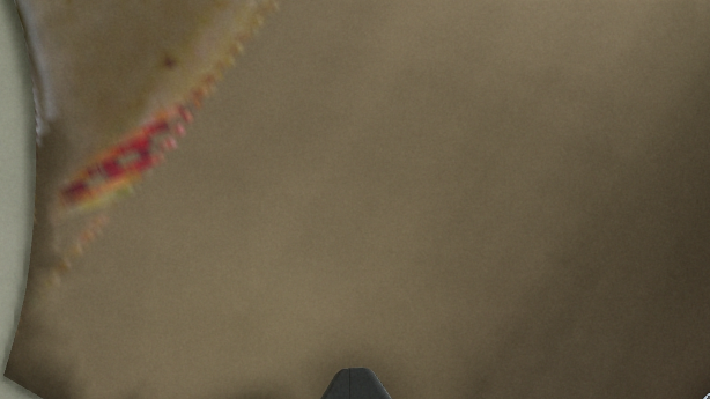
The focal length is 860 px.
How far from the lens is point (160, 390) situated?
127 millimetres

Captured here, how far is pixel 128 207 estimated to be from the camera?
127 mm

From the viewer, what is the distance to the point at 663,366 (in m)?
0.127

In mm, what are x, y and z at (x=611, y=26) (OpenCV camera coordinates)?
(38, -26, 127)

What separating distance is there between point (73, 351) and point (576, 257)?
76mm

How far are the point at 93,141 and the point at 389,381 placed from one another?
0.056m

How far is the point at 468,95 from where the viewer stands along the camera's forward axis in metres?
0.127

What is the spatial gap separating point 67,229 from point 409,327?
53 mm

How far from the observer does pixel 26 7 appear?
12.7 centimetres

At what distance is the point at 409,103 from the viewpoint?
0.417 ft

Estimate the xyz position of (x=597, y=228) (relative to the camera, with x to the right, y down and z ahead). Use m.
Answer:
(0.036, 0.004, 0.127)

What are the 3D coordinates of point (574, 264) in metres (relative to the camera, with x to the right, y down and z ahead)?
(0.032, 0.010, 0.127)

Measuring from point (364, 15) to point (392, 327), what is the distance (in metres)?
0.046

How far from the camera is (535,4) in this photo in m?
0.127

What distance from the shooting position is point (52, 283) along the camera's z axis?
12.7 cm

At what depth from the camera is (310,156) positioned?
0.127 metres

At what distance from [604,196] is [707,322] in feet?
0.079

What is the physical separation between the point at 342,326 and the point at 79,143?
0.047 metres
